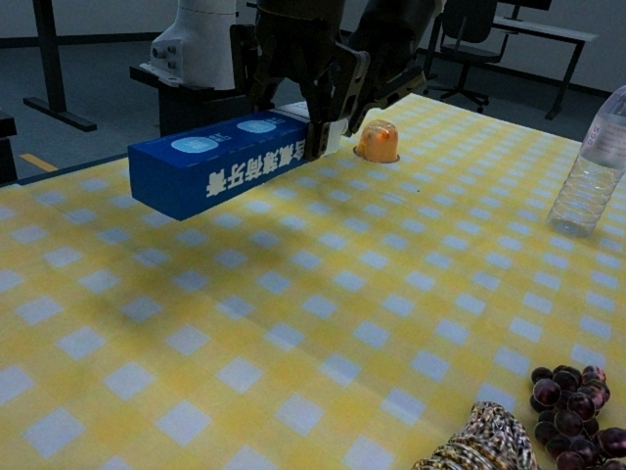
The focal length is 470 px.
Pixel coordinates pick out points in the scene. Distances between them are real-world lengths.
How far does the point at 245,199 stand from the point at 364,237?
16.1cm

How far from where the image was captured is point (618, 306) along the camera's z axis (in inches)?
19.53

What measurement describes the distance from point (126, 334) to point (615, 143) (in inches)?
22.74

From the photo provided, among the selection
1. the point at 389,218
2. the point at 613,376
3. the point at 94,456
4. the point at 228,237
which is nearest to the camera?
the point at 94,456

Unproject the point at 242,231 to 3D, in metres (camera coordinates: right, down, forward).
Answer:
(-0.080, -0.004, 0.531)

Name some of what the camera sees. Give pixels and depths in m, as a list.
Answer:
- orange jelly cup (383, 132): 0.763 m
- clear plastic bottle (595, 156): 0.576 m
- dark red grapes (562, 382): 0.352 m

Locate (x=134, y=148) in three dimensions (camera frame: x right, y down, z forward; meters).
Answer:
(-0.126, -0.061, 0.333)

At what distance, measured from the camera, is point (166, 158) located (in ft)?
1.068

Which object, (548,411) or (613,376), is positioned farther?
(613,376)

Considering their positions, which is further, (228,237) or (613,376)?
(228,237)

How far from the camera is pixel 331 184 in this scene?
0.674 metres

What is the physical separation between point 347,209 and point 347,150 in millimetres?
221

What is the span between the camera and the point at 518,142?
0.987 metres

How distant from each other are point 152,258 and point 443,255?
32.1 cm

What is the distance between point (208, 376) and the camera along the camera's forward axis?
1.144ft

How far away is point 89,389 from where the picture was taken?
32.7 centimetres

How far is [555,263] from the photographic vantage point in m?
0.560

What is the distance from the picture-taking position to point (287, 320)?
1.355 ft
